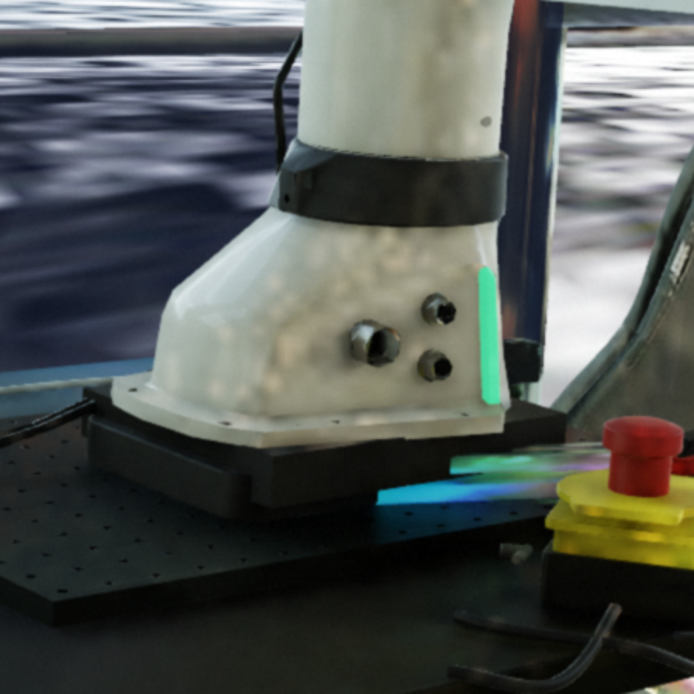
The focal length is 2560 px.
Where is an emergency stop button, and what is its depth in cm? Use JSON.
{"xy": [660, 559], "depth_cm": 122.2}
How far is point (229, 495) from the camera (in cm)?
128.5
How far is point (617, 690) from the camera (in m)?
1.19
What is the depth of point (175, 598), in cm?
118.6
